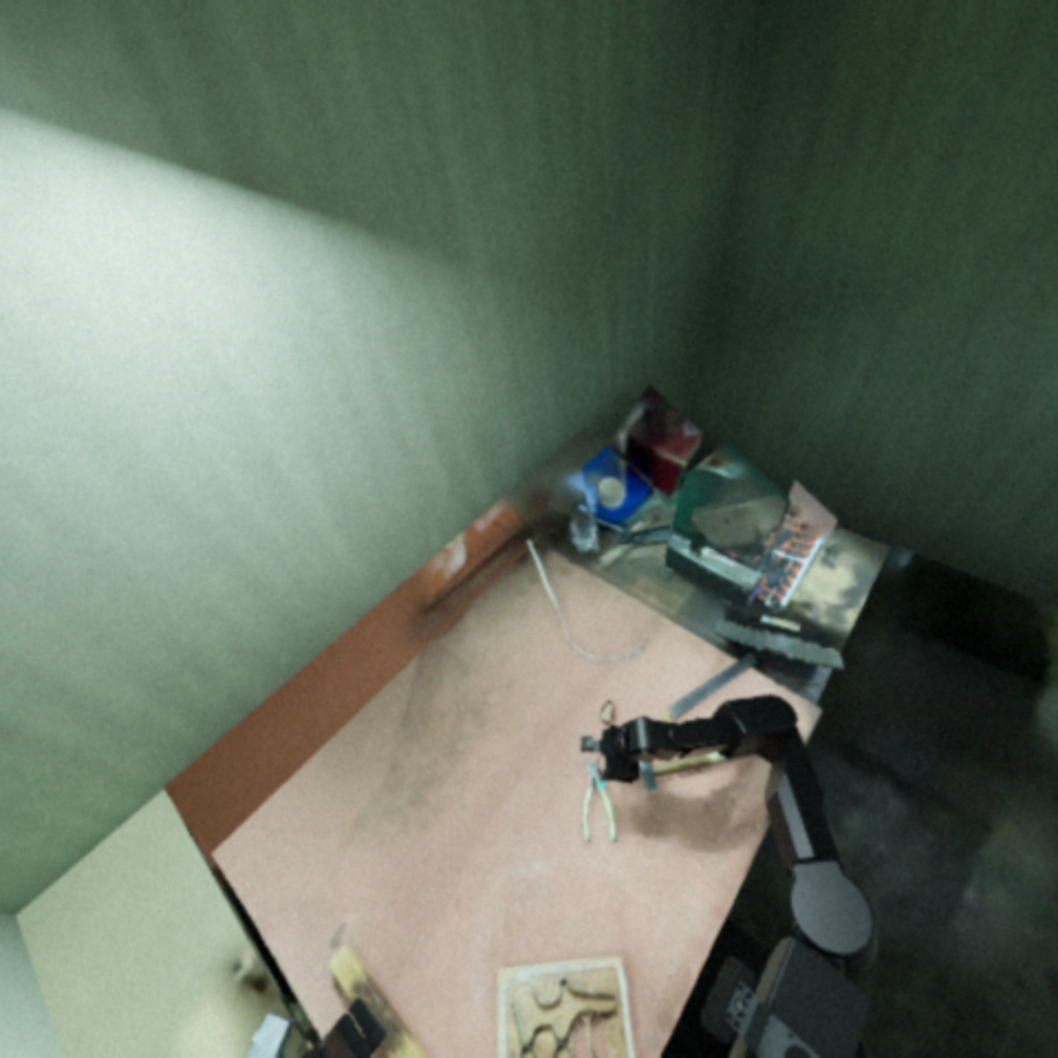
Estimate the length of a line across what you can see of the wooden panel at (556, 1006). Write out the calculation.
Physical size ~ 24.2 cm
Edge pixels: (498, 1006), (630, 1006)
Size in the image = 630 - 498 = 132 px
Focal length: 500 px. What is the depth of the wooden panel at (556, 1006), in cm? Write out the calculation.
Distance = focal length * physical size / size in the image = 500 * 24.2 / 132 = 91.7 cm
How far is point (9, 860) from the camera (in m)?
1.094
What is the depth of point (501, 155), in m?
1.323
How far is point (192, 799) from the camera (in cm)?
128.9
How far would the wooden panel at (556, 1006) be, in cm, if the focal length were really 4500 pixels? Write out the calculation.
Distance = focal length * physical size / size in the image = 4500 * 24.2 / 132 = 825.0 cm
